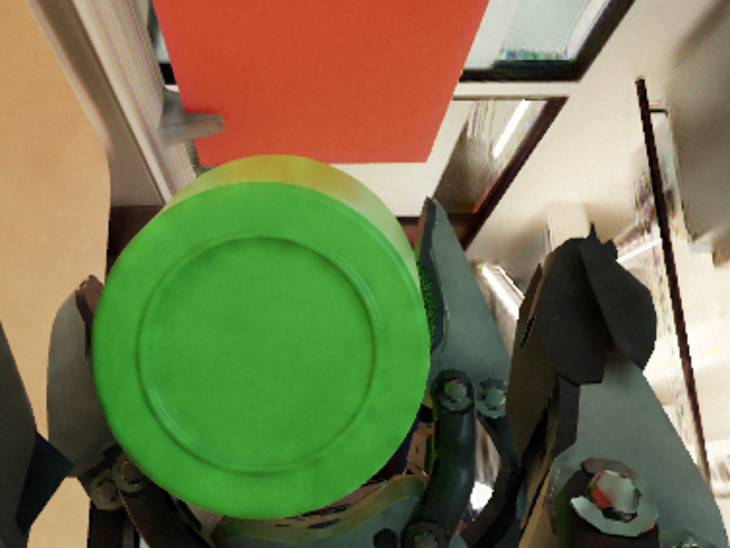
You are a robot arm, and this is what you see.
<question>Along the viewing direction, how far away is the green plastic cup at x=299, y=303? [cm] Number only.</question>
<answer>12.1</answer>
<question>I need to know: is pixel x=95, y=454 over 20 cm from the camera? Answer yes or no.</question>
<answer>No</answer>
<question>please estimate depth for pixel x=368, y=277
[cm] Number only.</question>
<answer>12.1</answer>
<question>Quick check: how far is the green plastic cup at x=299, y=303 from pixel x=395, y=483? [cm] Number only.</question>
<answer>8.2</answer>
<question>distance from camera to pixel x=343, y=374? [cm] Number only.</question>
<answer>12.2</answer>
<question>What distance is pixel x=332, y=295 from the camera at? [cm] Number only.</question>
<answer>12.1</answer>
